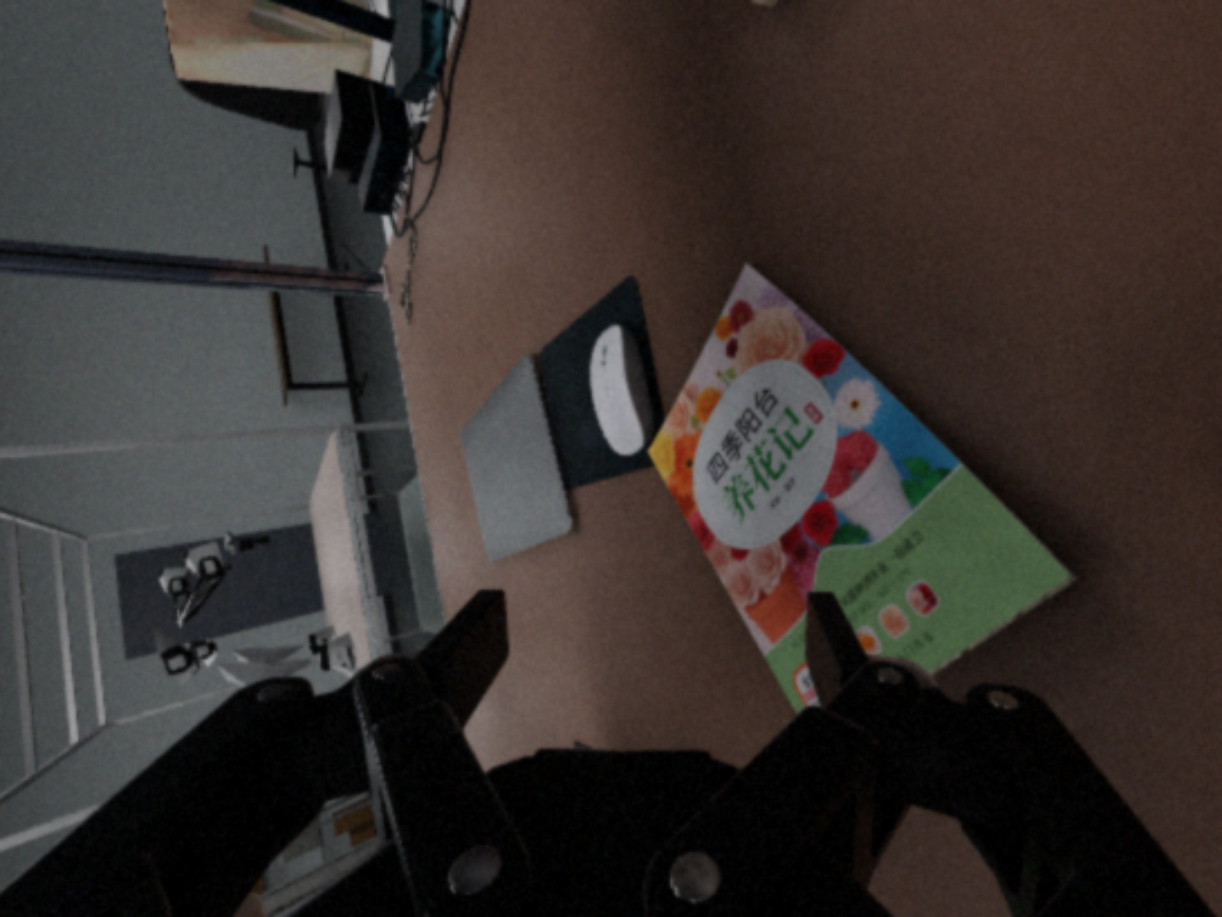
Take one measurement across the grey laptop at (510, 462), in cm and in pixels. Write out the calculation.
True span ~ 21.2 cm
Endpoints: (493, 390), (531, 546)
Span in pixels = sqrt((531 - 493)**2 + (546 - 390)**2) = 161 px
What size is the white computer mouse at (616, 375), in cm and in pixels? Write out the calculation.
True span ~ 11.0 cm
Endpoints: (607, 329), (632, 453)
Span in pixels = sqrt((632 - 607)**2 + (453 - 329)**2) = 126 px
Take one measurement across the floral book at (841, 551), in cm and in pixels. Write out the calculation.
True span ~ 23.9 cm
Endpoints: (681, 391), (951, 661)
Span in pixels = sqrt((951 - 681)**2 + (661 - 391)**2) = 382 px
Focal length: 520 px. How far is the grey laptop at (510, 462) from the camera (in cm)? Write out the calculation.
Distance = focal length * true span / span in pixels = 520 * 21.2 / 161 = 68.5 cm
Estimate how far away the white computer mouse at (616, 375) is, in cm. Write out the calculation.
Distance = focal length * true span / span in pixels = 520 * 11.0 / 126 = 45.4 cm
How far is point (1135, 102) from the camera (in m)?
0.191
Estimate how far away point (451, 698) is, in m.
0.116
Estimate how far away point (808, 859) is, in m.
0.067
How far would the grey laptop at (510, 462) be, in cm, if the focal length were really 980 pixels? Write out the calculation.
Distance = focal length * true span / span in pixels = 980 * 21.2 / 161 = 129.0 cm
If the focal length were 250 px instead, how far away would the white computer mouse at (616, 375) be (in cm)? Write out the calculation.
Distance = focal length * true span / span in pixels = 250 * 11.0 / 126 = 21.8 cm
